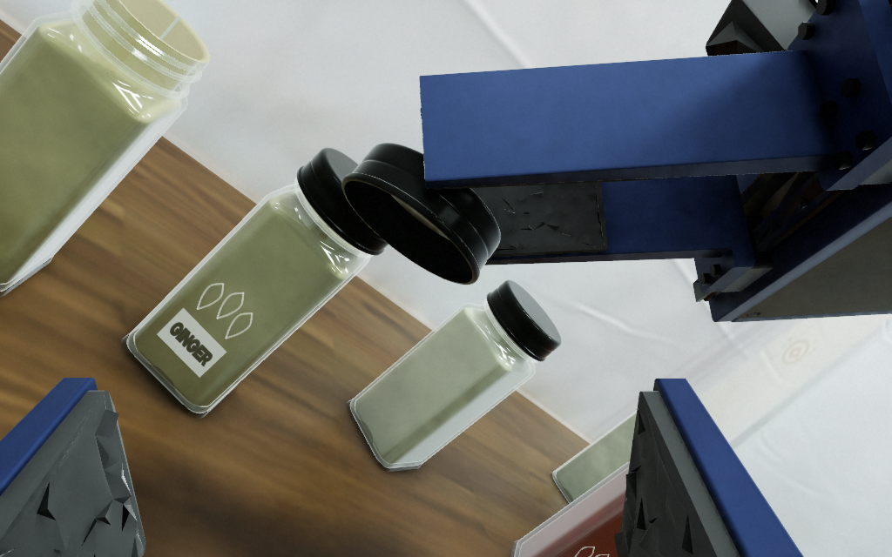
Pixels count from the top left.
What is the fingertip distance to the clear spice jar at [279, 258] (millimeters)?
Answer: 156
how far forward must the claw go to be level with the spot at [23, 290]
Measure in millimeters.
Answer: 140
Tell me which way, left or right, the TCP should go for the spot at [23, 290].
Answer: left
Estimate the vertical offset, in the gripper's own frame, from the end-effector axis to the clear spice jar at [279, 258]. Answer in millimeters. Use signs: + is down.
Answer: 33
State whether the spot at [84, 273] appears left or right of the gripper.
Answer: left
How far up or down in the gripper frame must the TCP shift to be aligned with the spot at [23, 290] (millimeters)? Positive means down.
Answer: 42
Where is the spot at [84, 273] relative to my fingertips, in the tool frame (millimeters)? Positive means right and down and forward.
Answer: (-128, 49, 168)
